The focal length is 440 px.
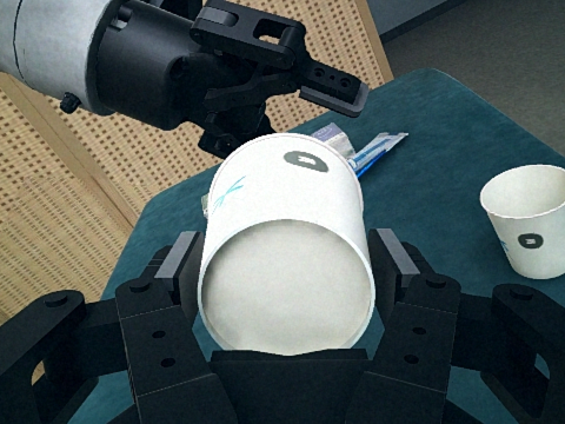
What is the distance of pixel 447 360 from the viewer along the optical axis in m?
0.074

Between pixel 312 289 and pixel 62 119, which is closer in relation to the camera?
pixel 312 289

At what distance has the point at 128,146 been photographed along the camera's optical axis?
4.126 ft

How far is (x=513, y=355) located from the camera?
0.103m

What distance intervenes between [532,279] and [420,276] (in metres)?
0.341

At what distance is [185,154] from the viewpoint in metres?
1.346

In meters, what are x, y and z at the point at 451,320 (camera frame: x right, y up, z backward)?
(0.033, -0.021, -0.085)

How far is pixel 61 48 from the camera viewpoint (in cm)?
26.0

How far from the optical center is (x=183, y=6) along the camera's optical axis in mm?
314

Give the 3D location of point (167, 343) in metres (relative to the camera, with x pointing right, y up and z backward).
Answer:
(-0.021, -0.024, -0.080)

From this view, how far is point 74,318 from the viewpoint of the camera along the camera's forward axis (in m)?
0.102

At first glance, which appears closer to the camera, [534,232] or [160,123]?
[160,123]

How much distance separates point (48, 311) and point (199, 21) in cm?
18.4

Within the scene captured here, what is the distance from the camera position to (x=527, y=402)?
9.8cm

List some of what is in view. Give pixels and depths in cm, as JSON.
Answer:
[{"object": "white paper cup", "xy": [532, 234], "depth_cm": 35.7}]

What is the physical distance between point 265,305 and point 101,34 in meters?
0.215

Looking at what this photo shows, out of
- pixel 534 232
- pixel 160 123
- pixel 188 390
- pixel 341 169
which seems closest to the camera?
pixel 188 390
